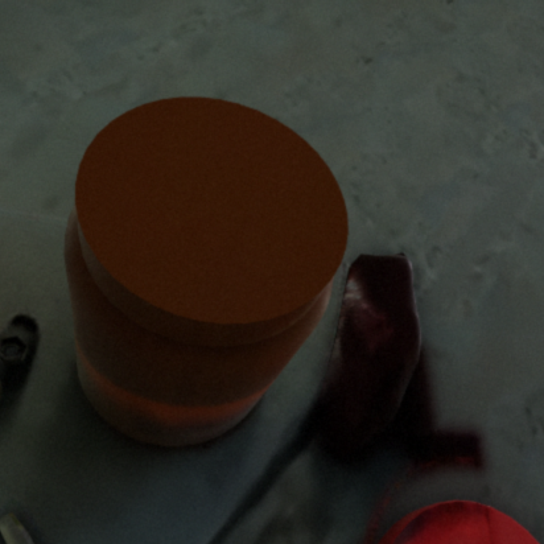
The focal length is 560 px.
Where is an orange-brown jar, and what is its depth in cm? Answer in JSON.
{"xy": [180, 250], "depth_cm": 16.0}
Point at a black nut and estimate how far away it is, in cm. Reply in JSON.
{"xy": [21, 353], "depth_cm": 25.5}
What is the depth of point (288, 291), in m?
0.17
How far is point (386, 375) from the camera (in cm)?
29.1
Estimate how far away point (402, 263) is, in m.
0.32
